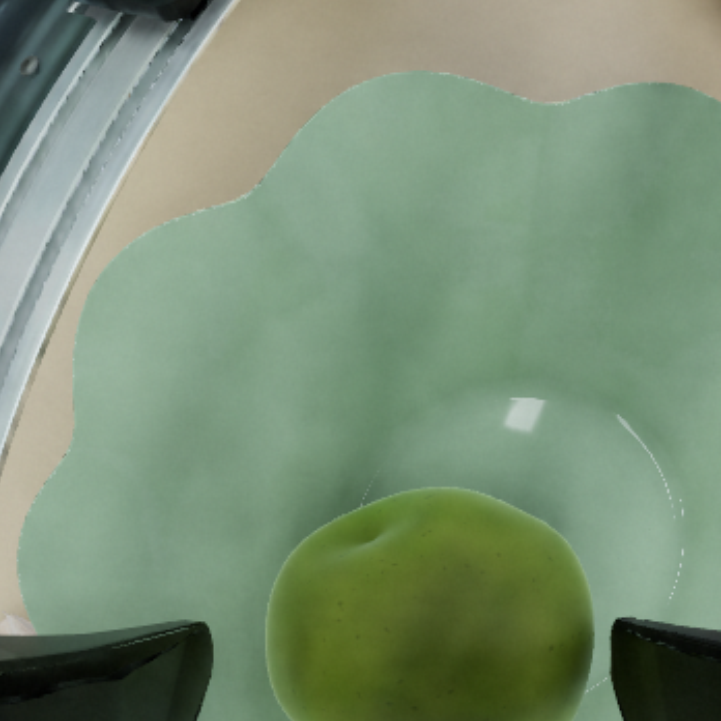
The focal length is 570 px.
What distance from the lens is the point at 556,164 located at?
119 millimetres

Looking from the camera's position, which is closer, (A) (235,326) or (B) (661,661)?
(B) (661,661)

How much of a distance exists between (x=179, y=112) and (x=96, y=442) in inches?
4.86

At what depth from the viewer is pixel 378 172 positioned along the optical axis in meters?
0.124

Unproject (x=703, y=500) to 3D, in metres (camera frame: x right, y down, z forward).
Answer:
(0.099, 0.044, 0.143)

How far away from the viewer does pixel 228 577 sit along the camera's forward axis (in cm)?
14.3

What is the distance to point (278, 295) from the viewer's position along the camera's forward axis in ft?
0.434

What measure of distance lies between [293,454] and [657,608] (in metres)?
0.119

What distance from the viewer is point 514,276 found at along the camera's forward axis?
13.9 centimetres

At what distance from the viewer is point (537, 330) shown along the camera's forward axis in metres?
0.147

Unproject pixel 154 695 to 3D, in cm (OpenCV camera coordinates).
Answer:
(-3.6, 5.8, 8.3)

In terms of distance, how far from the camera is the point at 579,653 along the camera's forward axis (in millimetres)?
94

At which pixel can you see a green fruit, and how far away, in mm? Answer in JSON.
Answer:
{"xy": [448, 595], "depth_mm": 92}

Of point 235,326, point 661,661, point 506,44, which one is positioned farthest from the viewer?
point 506,44

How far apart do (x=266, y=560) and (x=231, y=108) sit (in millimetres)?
146

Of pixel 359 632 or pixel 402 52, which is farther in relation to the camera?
pixel 402 52

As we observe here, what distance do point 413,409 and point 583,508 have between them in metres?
0.058

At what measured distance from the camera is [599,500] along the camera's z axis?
0.499 feet
